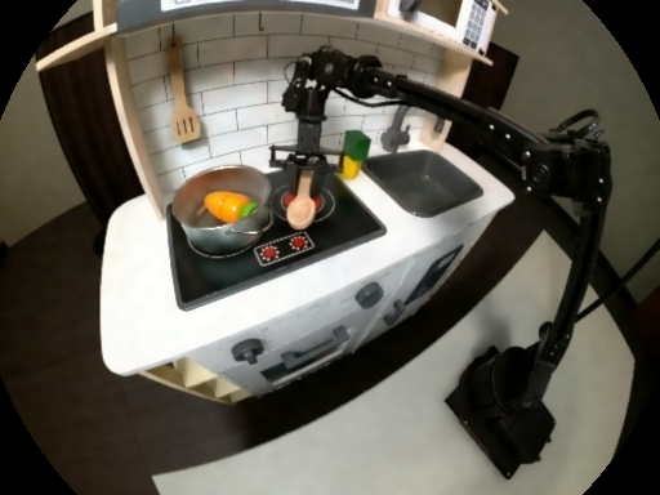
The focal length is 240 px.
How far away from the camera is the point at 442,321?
842 mm

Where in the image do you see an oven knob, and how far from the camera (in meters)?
(373, 297), 0.321 meters

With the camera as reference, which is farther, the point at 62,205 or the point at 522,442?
the point at 62,205

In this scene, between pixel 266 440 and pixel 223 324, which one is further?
pixel 266 440

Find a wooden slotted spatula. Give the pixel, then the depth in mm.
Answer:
(195, 134), 278 mm

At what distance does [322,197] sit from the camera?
1.138ft

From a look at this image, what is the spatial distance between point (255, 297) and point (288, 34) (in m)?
0.355

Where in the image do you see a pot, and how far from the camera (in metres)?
(237,175), 0.304 metres

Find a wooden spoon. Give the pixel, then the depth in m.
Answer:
(299, 208), 0.302 m

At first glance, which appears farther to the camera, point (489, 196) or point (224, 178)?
point (489, 196)

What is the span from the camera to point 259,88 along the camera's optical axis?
0.973 feet

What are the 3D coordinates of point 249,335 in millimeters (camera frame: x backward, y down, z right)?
(-250, 99, -90)

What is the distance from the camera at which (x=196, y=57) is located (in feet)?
0.704

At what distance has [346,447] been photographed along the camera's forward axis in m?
0.235

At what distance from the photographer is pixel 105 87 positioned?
1.560ft

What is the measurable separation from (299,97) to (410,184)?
1.165 ft

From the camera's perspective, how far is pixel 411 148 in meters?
0.513

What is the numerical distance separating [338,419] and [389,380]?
90mm

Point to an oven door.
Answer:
(339, 338)

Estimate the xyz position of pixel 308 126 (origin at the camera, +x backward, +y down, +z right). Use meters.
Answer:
(-0.265, -0.144, -0.025)

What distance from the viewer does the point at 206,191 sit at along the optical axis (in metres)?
0.300

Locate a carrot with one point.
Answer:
(214,206)

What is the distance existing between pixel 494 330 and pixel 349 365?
48.2 centimetres
